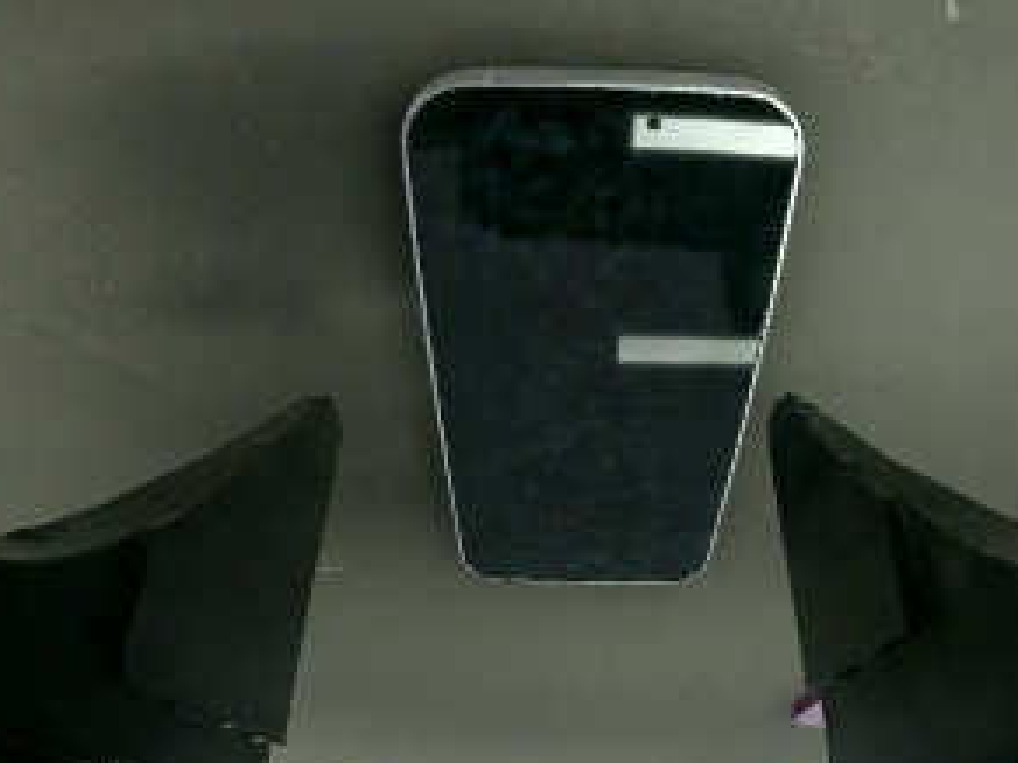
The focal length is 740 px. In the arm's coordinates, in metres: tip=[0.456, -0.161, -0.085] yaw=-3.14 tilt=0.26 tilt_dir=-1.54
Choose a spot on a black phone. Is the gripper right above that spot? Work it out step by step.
Black phone: pixel (641, 211)
Going straight down, the gripper lands at: (549, 339)
Gap right in the picture ≈ 0.017 m
Gap up in the picture ≈ 0.030 m
Picture right, in the arm's axes = (cos(yaw), sin(yaw)) = (cos(-3.14), sin(-3.14)) = (-1.000, -0.002)
Picture up, in the arm's axes = (-sin(yaw), cos(yaw)) = (0.002, -1.000)
Move = gap right × picture right + gap up × picture up = 0.017 × (-1.000, -0.002) + 0.030 × (0.002, -1.000) = (-0.017, -0.030) m
Goal = tip + move = (0.456, -0.161) + (-0.017, -0.030) = (0.439, -0.191) m
Distance to move = √((-0.017)² + (-0.030)²) = 0.034 m
Lined up (within 0.02 m)? 0.034 ≥ 0.02, so no
